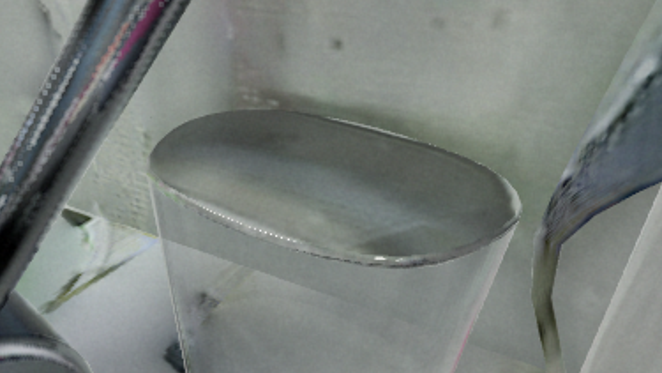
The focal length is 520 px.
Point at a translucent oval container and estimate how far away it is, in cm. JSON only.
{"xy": [295, 289], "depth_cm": 11.0}
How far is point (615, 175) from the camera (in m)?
0.10
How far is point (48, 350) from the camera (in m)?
0.07
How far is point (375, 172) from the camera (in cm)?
12.9
